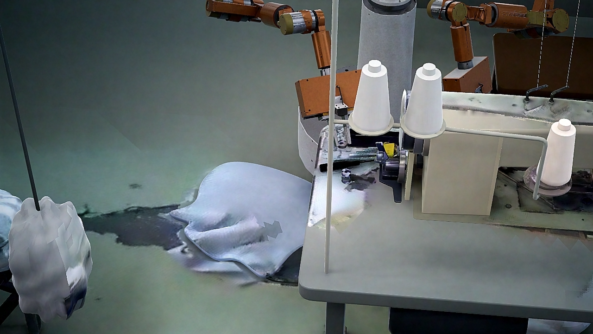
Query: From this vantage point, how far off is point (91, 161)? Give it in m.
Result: The distance between the lens and point (91, 161) is 3.64m.
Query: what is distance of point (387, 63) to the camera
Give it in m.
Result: Point (387, 63) has a depth from the camera of 3.07m.
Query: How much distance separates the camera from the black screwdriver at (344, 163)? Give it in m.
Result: The z-distance from the camera to the black screwdriver at (344, 163) is 2.38m.
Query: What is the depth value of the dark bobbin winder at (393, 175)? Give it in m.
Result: The camera sees the dark bobbin winder at (393, 175) at a depth of 2.35m.
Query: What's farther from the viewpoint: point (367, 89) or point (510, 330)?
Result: Between point (367, 89) and point (510, 330), the object deeper in the scene is point (510, 330).
